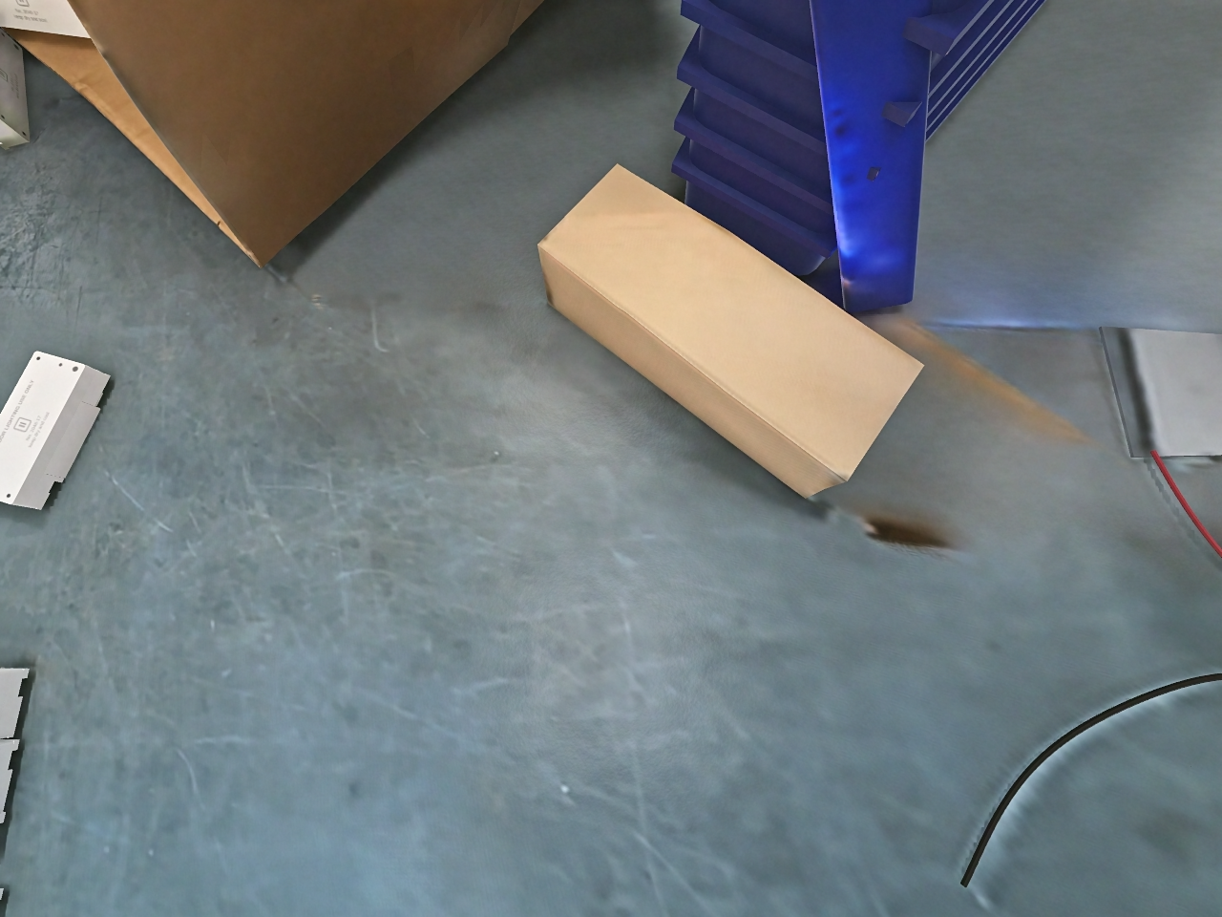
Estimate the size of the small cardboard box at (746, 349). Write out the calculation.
Actual span ~ 21.4 cm
Opposite edges: (559, 221), (875, 438)
Span in pixels = sqrt((875 - 559)**2 + (438 - 221)**2) = 383 px
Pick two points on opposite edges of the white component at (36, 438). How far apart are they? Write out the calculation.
Actual span ~ 9.4 cm
Opposite edges: (5, 502), (75, 362)
Span in pixels = sqrt((75 - 5)**2 + (502 - 362)**2) = 157 px
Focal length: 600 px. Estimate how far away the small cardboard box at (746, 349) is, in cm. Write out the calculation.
Depth = focal length * actual span / span in pixels = 600 * 21.4 / 383 = 33.5 cm
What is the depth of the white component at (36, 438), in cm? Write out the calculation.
Depth = focal length * actual span / span in pixels = 600 * 9.4 / 157 = 35.9 cm
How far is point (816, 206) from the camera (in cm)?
33.1
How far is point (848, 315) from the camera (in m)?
0.33
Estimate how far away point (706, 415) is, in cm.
37.6
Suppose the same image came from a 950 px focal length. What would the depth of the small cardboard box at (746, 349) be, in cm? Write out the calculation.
Depth = focal length * actual span / span in pixels = 950 * 21.4 / 383 = 53.1 cm
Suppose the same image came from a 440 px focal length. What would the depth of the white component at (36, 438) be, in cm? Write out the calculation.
Depth = focal length * actual span / span in pixels = 440 * 9.4 / 157 = 26.3 cm
